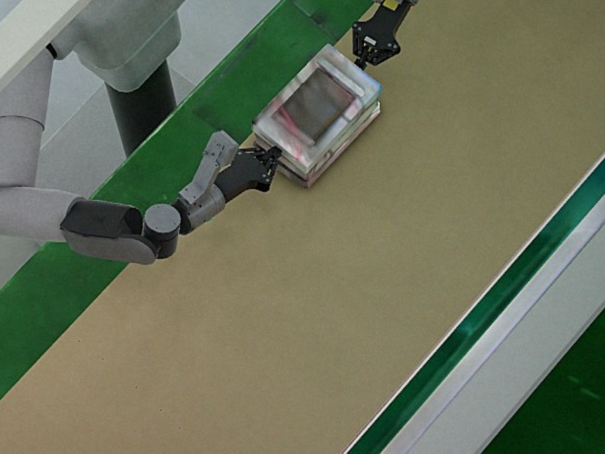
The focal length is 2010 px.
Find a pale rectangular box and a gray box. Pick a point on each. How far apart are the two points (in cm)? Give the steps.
Pale rectangular box: at (340, 149), depth: about 342.3 cm
Gray box: at (311, 115), depth: about 336.3 cm
Gap across the image: about 7.9 cm
Depth gap = 342.3 - 336.3 = 6.0 cm
Total distance = sqrt(gap across the image^2 + depth gap^2) = sqrt(7.9^2 + 6.0^2) = 9.9 cm
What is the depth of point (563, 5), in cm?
351.4
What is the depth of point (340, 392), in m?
3.249
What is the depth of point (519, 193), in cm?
336.6
